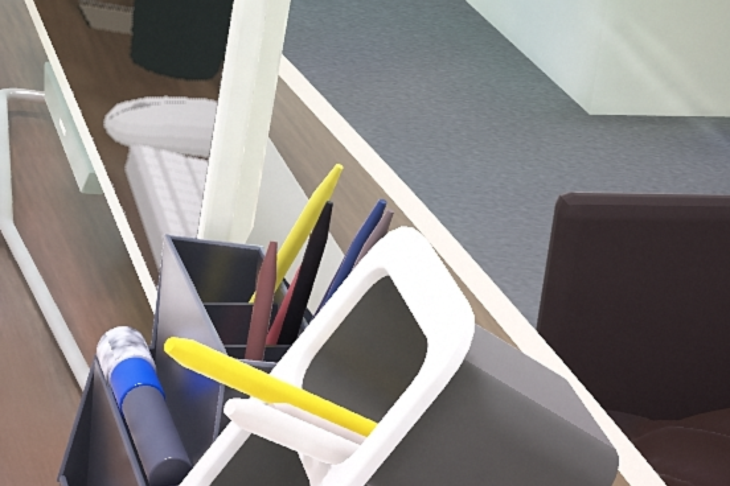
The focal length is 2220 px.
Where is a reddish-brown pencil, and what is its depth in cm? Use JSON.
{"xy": [262, 284], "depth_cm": 85.6}
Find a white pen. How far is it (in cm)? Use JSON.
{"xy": [296, 437], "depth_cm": 72.7}
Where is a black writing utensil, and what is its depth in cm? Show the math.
Position in the image: (312, 266)
Opposite edges: (285, 344), (330, 200)
Size in the image = √((330 - 285)² + (344 - 200)²) = 151 px
Actual size ≈ 6.2 cm
Depth = focal length × actual size / size in the image = 2220 × 6.2 / 151 = 91.2 cm
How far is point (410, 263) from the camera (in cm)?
77.7
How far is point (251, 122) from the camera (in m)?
1.011
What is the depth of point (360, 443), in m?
0.761
